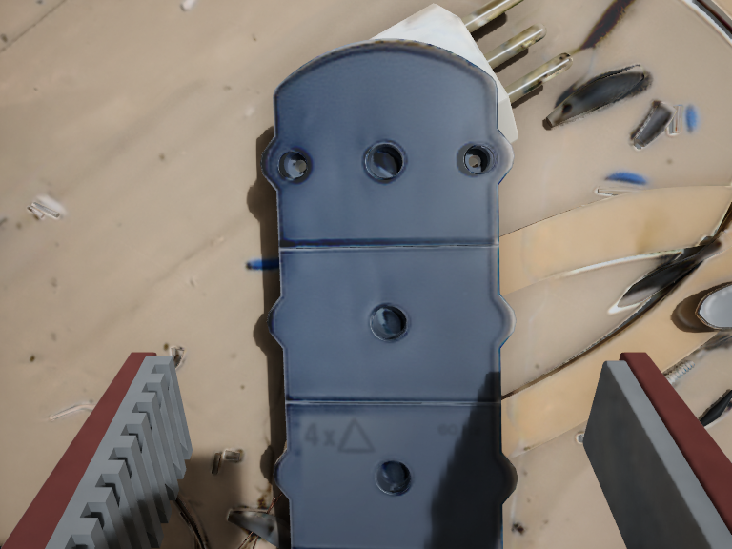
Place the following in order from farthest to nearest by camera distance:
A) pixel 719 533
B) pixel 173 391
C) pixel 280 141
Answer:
1. pixel 280 141
2. pixel 173 391
3. pixel 719 533

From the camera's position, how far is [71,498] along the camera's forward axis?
0.214 feet

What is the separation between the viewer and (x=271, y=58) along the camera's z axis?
0.146m

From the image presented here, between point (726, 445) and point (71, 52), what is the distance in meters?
0.195

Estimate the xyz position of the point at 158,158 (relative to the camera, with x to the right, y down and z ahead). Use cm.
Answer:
(-5.3, -2.9, 14.7)

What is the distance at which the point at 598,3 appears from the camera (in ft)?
0.477

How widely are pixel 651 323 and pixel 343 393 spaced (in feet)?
0.258

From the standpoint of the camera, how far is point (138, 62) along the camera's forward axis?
0.146m

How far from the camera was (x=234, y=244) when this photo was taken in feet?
0.483

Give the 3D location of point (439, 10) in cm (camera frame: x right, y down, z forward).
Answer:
(1.7, -6.1, 13.3)

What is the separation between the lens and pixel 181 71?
14.6cm

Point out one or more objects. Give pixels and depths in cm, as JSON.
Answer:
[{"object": "dark grey housing cover", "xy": [396, 418], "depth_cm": 12.4}, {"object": "curved tan strip", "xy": [662, 219], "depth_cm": 14.4}]

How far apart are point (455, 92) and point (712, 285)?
0.081 meters

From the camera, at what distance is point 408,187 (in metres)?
0.120

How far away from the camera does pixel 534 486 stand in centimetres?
14.9

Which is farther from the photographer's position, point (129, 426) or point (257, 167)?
point (257, 167)

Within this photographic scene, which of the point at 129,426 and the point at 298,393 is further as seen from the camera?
the point at 298,393
